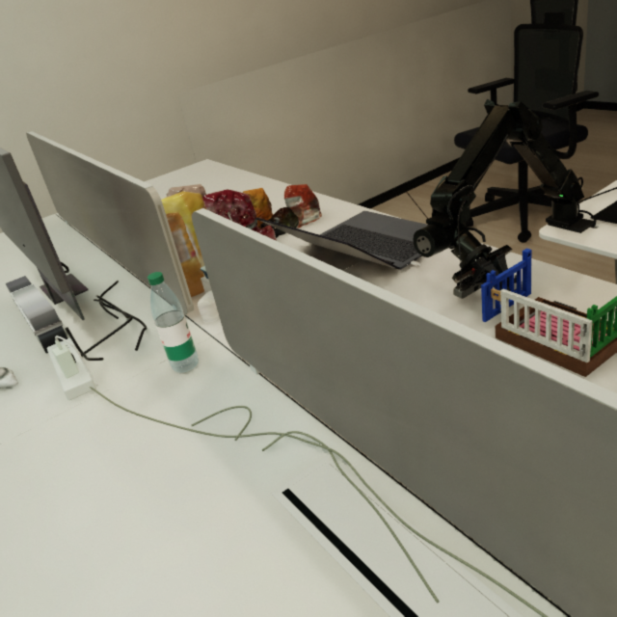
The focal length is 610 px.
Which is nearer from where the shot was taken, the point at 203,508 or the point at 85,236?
the point at 203,508

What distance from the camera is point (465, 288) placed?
1.32m

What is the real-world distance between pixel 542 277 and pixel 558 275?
3.6 cm

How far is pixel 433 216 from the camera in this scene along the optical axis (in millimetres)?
1299

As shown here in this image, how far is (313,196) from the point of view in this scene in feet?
6.20

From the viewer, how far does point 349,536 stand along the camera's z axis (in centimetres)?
87.3

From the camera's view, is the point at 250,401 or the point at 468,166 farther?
the point at 468,166

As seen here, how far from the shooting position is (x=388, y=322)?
760 millimetres

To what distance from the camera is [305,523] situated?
0.91 m

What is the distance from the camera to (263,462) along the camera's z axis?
40.76 inches

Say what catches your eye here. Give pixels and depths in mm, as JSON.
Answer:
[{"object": "monitor", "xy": [21, 201], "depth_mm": 1250}, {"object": "clear water bottle", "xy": [166, 324], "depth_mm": 1245}, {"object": "panel", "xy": [548, 340], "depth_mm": 1111}, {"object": "laptop", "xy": [398, 251], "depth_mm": 1596}]

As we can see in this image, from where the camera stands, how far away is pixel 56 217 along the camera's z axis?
2.43 meters

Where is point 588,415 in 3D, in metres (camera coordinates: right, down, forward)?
(0.254, 0.097, 0.552)

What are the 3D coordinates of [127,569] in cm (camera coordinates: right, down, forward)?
(-26.6, 38.3, 89.5)

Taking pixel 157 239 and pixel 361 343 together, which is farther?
pixel 157 239

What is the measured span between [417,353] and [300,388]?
0.40m

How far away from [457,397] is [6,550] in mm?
757

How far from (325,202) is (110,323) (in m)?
0.83
